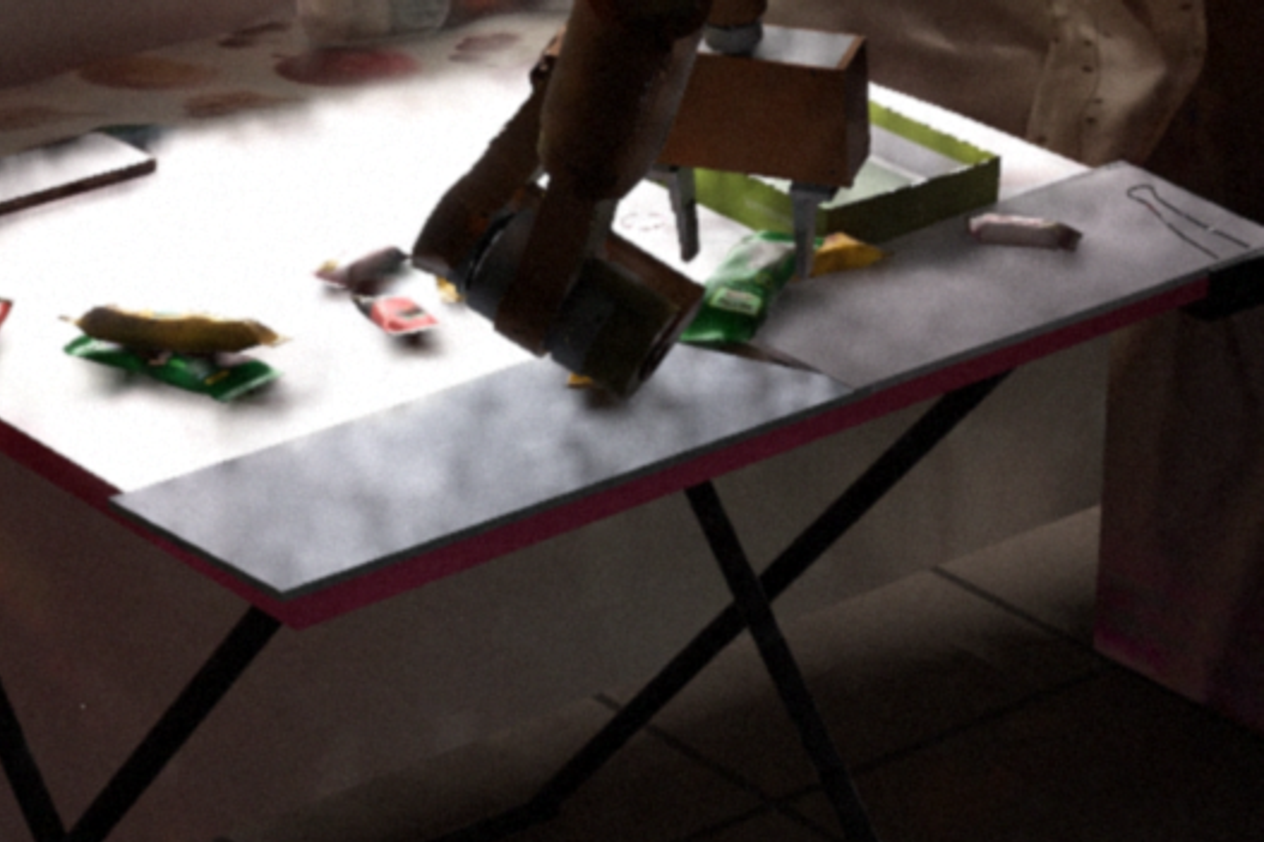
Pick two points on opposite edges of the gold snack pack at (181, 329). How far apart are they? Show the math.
Physical span ≈ 14.4 cm
Edges: (57, 317), (287, 341)
Span in pixels = √((287 − 57)² + (341 − 317)²) = 231 px
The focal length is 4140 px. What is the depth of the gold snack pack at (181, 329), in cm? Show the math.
Distance from the camera = focal length × physical span ÷ span in pixels = 4140 × 14.4 ÷ 231 = 258.1 cm
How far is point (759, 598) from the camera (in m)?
3.066
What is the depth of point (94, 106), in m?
2.960
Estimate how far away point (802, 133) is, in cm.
251.0
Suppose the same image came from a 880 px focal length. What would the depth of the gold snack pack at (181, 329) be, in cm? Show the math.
Distance from the camera = focal length × physical span ÷ span in pixels = 880 × 14.4 ÷ 231 = 54.9 cm
